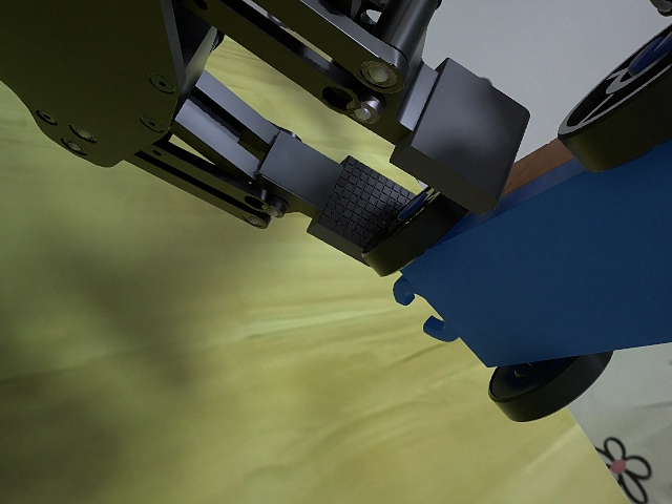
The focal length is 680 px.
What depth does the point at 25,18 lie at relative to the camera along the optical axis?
0.357 feet

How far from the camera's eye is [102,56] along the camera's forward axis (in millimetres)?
110

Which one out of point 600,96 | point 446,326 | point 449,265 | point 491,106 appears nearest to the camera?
point 600,96

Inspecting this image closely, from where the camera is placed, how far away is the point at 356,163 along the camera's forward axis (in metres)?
0.149

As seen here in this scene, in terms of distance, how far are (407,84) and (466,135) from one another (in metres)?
0.012

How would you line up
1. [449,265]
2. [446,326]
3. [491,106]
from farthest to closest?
[446,326], [449,265], [491,106]

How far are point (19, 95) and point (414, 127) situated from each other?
0.272 feet

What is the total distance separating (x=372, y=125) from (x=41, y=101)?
70 millimetres

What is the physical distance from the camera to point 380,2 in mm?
103

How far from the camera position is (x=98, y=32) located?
0.104 metres

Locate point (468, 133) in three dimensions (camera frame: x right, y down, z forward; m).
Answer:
(0.021, -0.019, 0.107)

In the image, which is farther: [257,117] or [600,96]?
[257,117]

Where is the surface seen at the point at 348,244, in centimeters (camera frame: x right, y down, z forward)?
(0.3, -0.2, 14.7)

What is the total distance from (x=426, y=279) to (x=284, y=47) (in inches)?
2.46

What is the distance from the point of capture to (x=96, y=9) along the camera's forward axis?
0.323 ft

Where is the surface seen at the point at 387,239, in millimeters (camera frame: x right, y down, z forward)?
(9, -2, 124)

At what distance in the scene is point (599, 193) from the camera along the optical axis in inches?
3.65

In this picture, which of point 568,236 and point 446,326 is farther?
point 446,326

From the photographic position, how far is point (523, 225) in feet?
0.354

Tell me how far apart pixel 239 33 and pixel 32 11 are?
0.036 meters

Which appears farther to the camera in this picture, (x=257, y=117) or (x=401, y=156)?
(x=257, y=117)

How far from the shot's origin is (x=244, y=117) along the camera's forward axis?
14.2 centimetres
